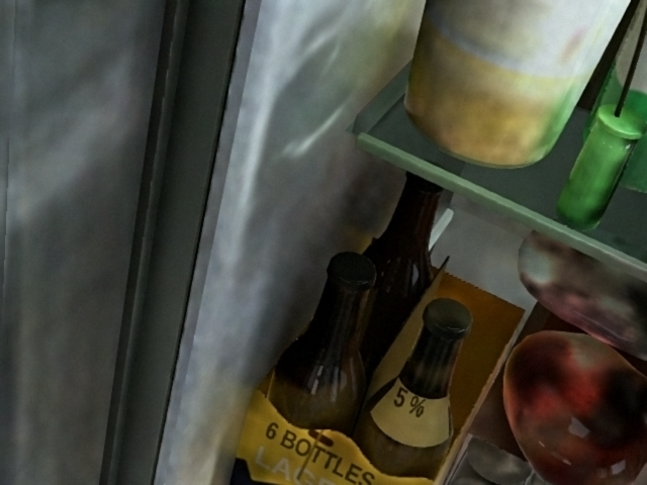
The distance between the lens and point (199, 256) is 51.4cm.
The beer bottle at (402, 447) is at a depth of 65.7cm.
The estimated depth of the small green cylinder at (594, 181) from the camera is 54.9cm.
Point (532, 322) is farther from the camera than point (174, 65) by 38.0cm.
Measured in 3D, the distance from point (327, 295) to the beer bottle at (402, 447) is 10.3cm.
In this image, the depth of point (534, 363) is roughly 72.3cm.
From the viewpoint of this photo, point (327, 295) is 64.1cm away.
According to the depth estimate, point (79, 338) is 49.4cm from the camera.
